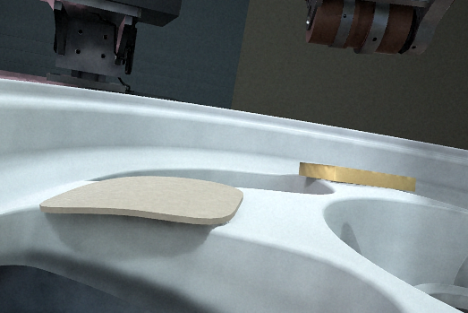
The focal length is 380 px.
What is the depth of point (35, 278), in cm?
20.1
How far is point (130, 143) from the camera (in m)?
0.266
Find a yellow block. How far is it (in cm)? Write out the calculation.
Pixel: (362, 177)
Endpoints: (298, 168), (415, 184)
Size in pixels = √((415 - 298)² + (184 - 168)²) = 118 px
Actual size ≈ 7.8 cm
Depth = focal length · actual size / size in pixels = 380 · 7.8 / 118 = 25.1 cm
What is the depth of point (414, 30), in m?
0.453
